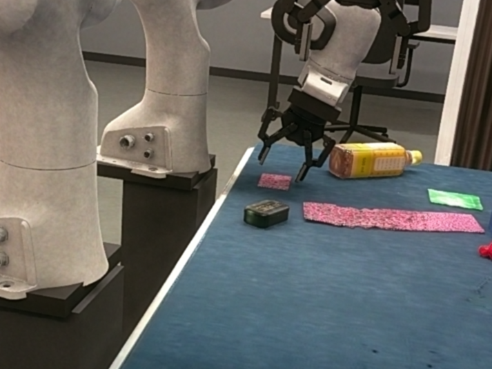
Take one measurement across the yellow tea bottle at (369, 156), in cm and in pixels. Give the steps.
True span ≈ 6.7 cm
Opposite edges: (369, 143), (371, 176)
Apparent span = √((371 − 369)² + (176 − 143)²) = 33 px
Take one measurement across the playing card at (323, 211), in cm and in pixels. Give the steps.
True span ≈ 5.6 cm
Opposite edges: (303, 210), (337, 213)
Apparent span = √((337 − 303)² + (213 − 210)²) = 34 px
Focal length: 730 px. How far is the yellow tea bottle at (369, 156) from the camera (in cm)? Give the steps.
Depth = focal length × true span ÷ apparent span = 730 × 6.7 ÷ 33 = 148.2 cm
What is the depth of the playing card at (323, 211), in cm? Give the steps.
Depth = focal length × true span ÷ apparent span = 730 × 5.6 ÷ 34 = 120.2 cm
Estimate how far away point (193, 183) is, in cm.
128.7
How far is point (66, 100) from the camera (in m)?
0.773
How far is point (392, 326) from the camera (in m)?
0.868
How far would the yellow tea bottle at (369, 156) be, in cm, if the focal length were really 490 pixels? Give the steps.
Depth = focal length × true span ÷ apparent span = 490 × 6.7 ÷ 33 = 99.5 cm
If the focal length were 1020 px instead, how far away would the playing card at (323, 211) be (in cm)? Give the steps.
Depth = focal length × true span ÷ apparent span = 1020 × 5.6 ÷ 34 = 168.0 cm
